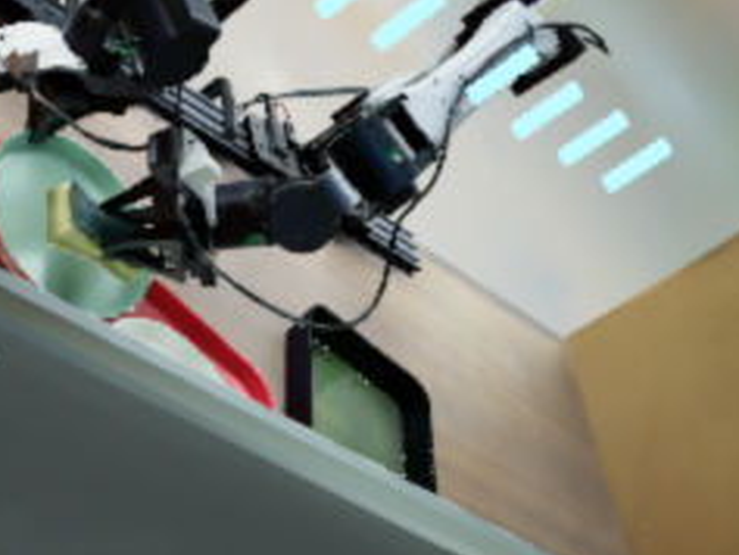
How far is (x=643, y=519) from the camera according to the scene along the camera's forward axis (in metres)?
2.108

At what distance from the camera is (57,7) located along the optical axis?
5.565ft

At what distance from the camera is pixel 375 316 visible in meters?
1.905

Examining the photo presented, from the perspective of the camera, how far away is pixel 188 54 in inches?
53.30

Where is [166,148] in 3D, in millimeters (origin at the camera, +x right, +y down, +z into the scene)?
(-165, -105, 1375)

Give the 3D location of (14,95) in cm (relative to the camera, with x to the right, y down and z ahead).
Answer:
(-33.1, -17.0, 156.8)

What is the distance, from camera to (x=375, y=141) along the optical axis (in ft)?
4.661

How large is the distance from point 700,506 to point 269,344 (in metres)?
0.658

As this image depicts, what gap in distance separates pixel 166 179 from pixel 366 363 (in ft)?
1.491

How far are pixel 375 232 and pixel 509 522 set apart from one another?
1.204ft

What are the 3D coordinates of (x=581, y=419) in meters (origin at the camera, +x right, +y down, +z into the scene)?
(0.271, 0.183, 2.205)

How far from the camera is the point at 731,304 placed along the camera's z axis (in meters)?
2.169

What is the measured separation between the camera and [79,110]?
1.476 metres

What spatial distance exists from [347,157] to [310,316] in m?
0.302

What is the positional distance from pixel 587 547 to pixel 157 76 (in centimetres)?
91.8

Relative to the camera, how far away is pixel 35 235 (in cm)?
144.8

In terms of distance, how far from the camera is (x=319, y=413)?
1671 mm
